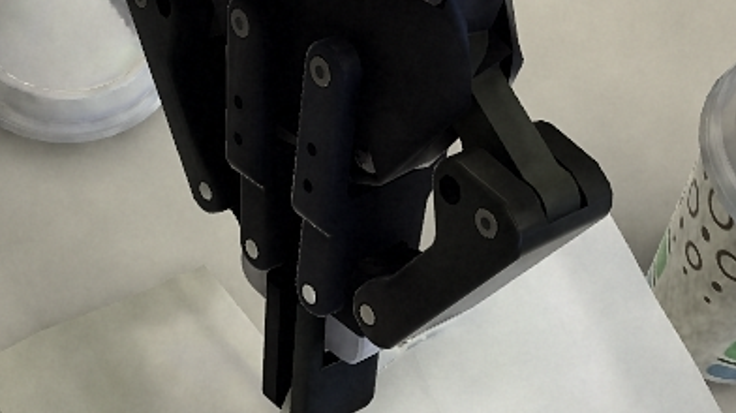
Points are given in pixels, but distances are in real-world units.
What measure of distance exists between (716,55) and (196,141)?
35.0cm

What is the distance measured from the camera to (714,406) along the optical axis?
428mm

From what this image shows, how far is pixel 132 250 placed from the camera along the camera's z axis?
52.0cm

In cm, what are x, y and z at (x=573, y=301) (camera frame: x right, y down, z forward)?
(5.6, 2.6, 38.7)

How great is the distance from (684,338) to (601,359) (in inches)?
5.07

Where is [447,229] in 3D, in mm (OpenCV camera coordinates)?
(15, 4, 264)

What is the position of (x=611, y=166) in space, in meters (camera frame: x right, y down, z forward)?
(0.098, -0.016, 0.574)

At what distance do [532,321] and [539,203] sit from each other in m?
0.126

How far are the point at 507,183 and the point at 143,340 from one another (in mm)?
271

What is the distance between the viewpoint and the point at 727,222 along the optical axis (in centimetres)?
45.1

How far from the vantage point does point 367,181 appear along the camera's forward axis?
287 millimetres

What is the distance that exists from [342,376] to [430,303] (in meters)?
0.062

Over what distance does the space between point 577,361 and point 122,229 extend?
203 millimetres

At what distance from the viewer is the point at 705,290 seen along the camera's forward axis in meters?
0.484

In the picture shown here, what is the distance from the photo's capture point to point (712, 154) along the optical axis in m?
0.441

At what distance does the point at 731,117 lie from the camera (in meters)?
0.441

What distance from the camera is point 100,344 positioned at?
496mm

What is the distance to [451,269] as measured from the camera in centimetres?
26.7
